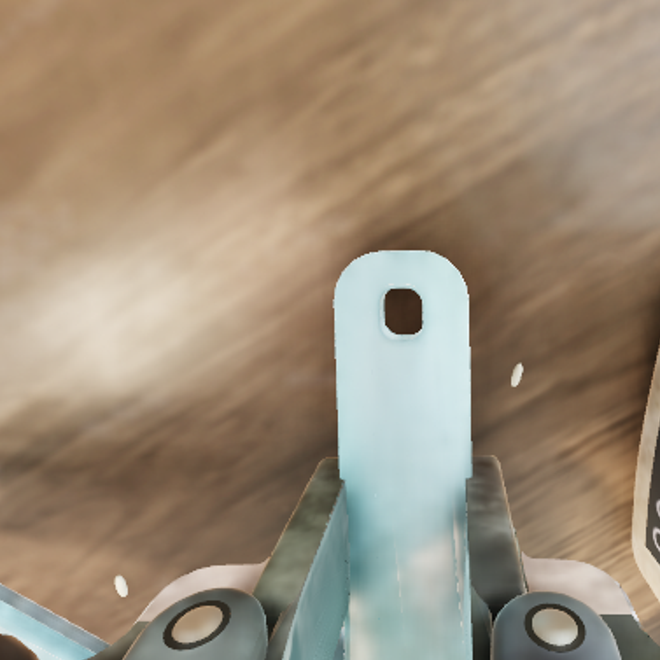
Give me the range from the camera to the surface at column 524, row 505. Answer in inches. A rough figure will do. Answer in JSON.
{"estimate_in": 5}
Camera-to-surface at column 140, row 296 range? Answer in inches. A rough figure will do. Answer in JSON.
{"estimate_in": 4}
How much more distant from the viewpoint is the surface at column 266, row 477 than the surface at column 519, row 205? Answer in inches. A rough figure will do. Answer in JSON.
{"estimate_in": 1}
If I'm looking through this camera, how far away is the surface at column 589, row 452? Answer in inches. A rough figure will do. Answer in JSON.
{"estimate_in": 4}
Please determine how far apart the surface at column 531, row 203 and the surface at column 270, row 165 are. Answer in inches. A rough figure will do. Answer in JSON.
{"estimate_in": 2}
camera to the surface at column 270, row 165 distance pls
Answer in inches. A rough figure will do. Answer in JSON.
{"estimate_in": 4}
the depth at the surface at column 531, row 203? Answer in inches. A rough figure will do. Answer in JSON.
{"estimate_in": 4}
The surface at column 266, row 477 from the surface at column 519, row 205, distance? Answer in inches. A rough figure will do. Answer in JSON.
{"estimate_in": 3}
